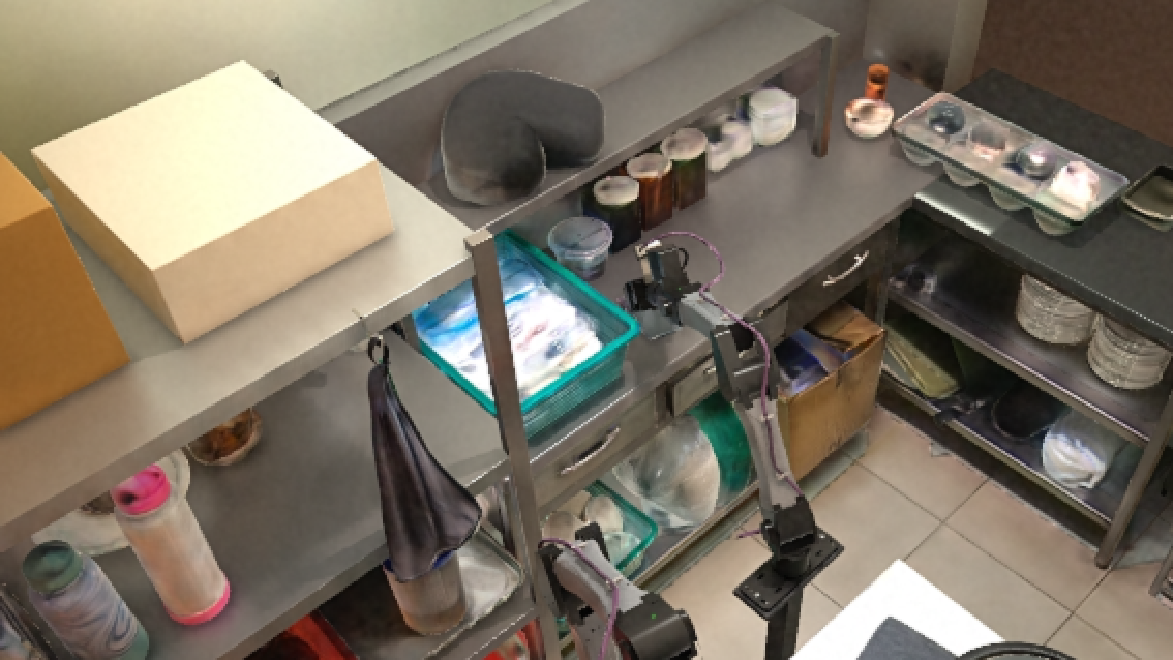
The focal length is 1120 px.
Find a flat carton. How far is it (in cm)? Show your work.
Position in the image: (203, 218)
Edges: (97, 253), (332, 126)
Size in pixels = √((332 - 97)² + (253 - 126)²) = 267 px
Physical size ≈ 34.8 cm
Depth = focal length × physical size / size in pixels = 1120 × 34.8 / 267 = 146.0 cm
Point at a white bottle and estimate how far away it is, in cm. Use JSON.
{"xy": [193, 570], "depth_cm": 155.8}
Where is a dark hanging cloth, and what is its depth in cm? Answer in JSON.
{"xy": [412, 474], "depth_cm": 162.3}
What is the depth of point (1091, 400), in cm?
266.6
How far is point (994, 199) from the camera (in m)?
2.626
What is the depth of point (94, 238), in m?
1.491
